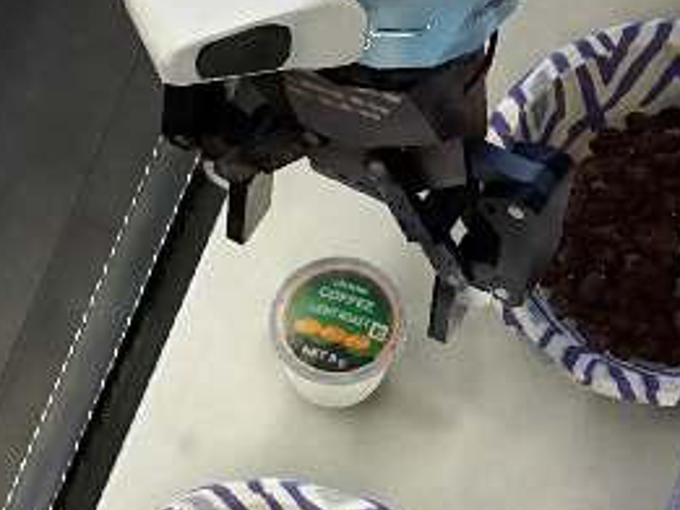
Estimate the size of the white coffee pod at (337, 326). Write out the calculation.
Physical size ≈ 5.3 cm
Edge pixels: (289, 375), (389, 275)
Apparent size = √((389 − 289)² + (375 − 275)²) = 141 px
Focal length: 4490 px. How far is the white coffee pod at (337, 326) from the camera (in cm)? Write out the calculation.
Distance = focal length × physical size / apparent size = 4490 × 5.3 / 141 = 168.8 cm
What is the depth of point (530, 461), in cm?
165.8
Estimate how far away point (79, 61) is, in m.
2.66
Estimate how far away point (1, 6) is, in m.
2.68
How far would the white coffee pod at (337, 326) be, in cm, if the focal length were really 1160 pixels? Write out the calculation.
Distance = focal length × physical size / apparent size = 1160 × 5.3 / 141 = 43.6 cm
